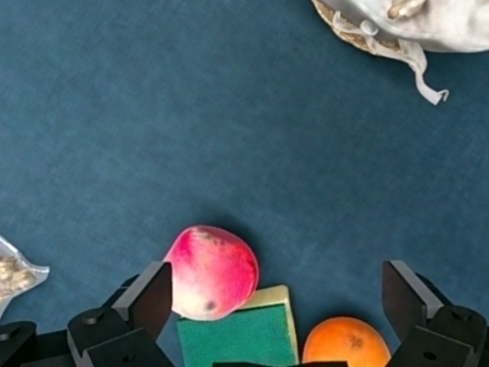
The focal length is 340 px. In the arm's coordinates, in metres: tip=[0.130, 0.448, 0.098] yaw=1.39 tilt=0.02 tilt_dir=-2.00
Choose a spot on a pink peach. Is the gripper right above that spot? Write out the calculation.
Pink peach: pixel (208, 290)
Going straight down, the gripper lands at: (279, 195)
Gap right in the image ≈ -0.050 m
Gap up in the image ≈ -0.051 m
Image right, in the arm's axes = (cos(yaw), sin(yaw)) = (cos(1.39), sin(1.39)) = (0.180, 0.984)
Image up, in the arm's axes = (-sin(yaw), cos(yaw)) = (-0.984, 0.180)
Move = gap right × image right + gap up × image up = -0.050 × (0.180, 0.984) + (-0.051) × (-0.984, 0.180) = (0.041, -0.058) m
Target = tip + move = (0.130, 0.448) + (0.041, -0.058) = (0.171, 0.390) m
Distance to move = √(0.041² + (-0.058)²) = 0.071 m
Lined up (within 0.02 m)? 0.071 ≥ 0.02, so no
